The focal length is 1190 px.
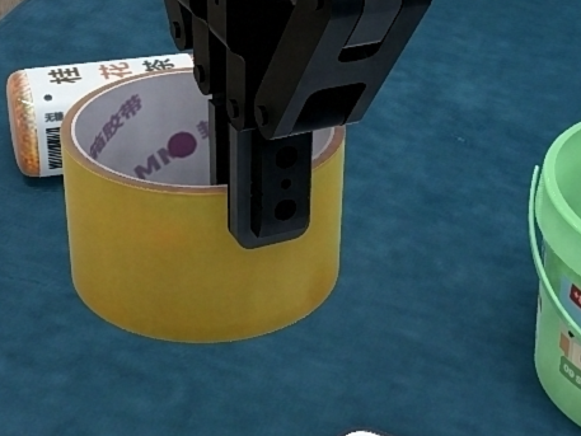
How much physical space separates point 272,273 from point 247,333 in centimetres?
2.1

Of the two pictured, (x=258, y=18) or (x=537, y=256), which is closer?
(x=258, y=18)

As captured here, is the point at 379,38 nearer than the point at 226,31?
Yes

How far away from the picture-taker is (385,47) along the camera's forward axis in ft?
0.862

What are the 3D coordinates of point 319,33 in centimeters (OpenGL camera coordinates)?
(0.6, 3.8, -24.8)

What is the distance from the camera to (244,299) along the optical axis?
346 mm

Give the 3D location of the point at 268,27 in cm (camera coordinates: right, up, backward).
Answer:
(-0.5, 4.6, -28.8)

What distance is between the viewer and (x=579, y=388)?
1.901 feet

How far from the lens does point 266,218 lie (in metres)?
0.317

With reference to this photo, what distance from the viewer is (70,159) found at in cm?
34.4

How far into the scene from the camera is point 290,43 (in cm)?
26.3

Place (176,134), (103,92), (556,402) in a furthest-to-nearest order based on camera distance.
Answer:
(556,402) → (176,134) → (103,92)

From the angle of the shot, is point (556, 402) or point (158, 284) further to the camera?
point (556, 402)

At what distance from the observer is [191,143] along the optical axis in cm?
40.8

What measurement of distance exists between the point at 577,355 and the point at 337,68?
34.5cm

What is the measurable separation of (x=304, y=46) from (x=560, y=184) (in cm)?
36.4

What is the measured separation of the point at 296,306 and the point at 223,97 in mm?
71

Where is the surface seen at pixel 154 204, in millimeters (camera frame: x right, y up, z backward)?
(-37, 4, -329)

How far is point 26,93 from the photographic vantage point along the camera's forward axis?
71.9cm

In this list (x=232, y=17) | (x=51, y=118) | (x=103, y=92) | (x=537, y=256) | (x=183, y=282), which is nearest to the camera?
(x=232, y=17)

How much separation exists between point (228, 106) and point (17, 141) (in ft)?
1.470

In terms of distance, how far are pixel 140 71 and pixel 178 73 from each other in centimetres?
35.8

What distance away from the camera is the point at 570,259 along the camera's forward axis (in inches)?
21.14
